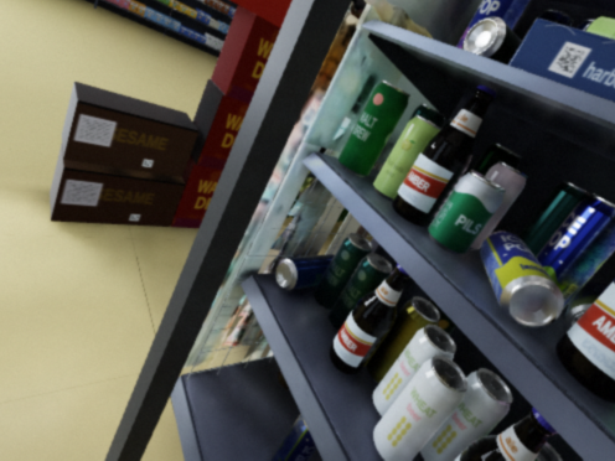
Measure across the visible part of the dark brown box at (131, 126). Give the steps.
Actual span ≈ 29.2 cm
Endpoints: (121, 168), (138, 99)
Span in the image = √((138 − 121)² + (168 − 99)²) = 71 px
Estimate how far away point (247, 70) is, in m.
1.373
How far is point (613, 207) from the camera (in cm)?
42.4
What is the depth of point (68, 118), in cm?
126.4
